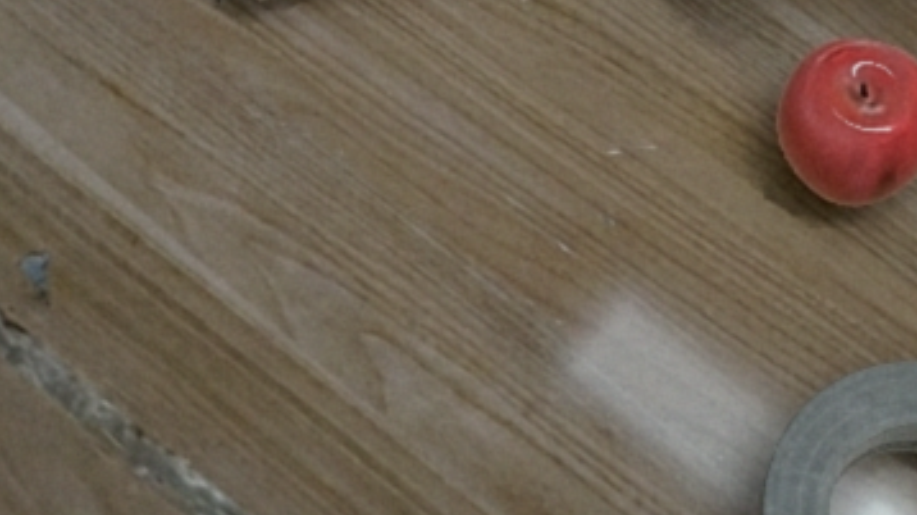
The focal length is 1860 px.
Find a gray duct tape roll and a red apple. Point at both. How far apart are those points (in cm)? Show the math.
Gray duct tape roll: at (818, 454), depth: about 76.8 cm
Red apple: at (831, 108), depth: about 81.6 cm
Difference in the image plane: about 14.1 cm
Depth difference = 81.6 - 76.8 = 4.8 cm
Straight-line distance = sqrt(difference in the image plane^2 + depth difference^2) = sqrt(14.1^2 + 4.8^2) = 14.9 cm
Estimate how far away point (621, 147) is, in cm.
88.9
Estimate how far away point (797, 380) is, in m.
0.833
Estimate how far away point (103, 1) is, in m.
0.939
